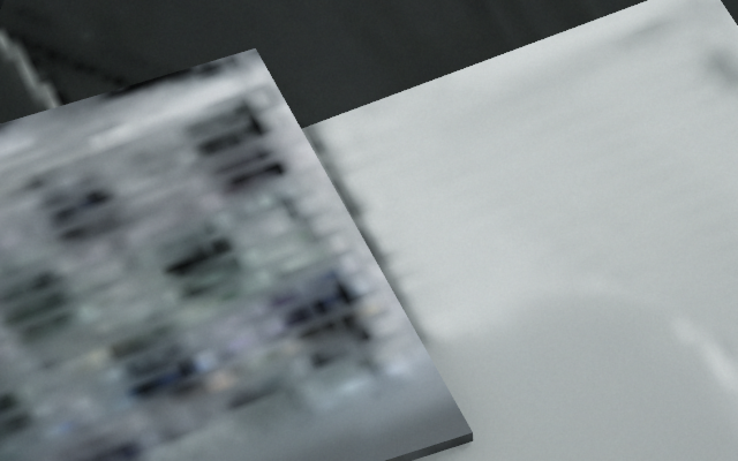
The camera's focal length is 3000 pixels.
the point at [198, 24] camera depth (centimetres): 159
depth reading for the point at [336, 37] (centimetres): 157
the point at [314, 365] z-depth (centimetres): 72
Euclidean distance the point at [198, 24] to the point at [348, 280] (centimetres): 86
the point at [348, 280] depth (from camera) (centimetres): 73
